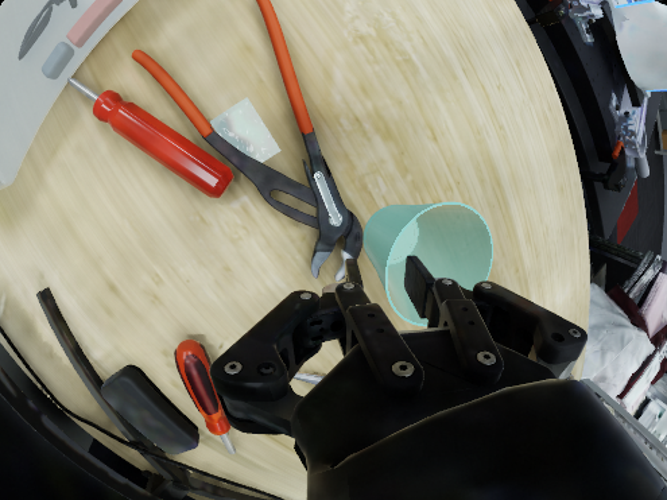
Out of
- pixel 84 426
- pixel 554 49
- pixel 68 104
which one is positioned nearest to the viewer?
pixel 68 104

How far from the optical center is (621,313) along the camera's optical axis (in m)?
0.56

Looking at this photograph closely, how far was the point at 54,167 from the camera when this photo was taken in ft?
0.50

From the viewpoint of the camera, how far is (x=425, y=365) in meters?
0.08

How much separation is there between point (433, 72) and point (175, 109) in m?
0.21

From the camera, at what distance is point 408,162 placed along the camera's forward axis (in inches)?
8.74

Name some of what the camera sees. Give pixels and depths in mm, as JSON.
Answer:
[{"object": "pink towel", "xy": [654, 301], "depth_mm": 508}, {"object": "black whiteboard eraser", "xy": [121, 390], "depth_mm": 196}, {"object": "pliers", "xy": [346, 225], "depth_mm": 213}]

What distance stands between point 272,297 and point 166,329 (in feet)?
0.34

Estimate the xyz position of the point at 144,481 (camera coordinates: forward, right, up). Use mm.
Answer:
(594, -644, -786)

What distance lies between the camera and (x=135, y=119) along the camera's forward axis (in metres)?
0.15

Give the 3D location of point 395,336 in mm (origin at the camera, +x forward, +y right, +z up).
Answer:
(82, 19, -26)

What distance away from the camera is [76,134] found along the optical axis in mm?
151

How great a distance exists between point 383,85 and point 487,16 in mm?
160

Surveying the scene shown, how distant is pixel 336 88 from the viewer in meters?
0.19

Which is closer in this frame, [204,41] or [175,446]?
[204,41]

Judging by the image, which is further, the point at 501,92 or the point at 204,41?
the point at 501,92

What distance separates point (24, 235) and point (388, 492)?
326mm

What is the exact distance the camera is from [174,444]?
226mm
